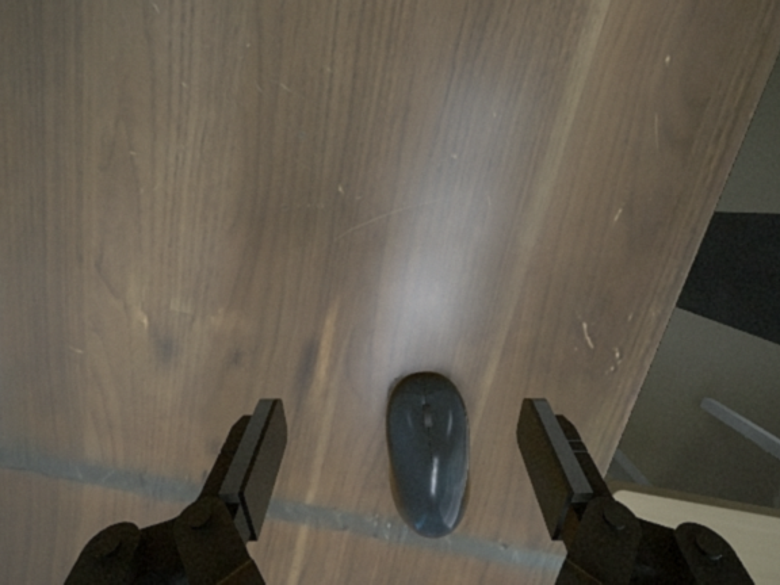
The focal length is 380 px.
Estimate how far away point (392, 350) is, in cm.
26.7
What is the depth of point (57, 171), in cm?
23.7
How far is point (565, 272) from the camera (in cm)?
25.5
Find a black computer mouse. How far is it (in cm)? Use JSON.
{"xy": [420, 473], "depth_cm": 24.3}
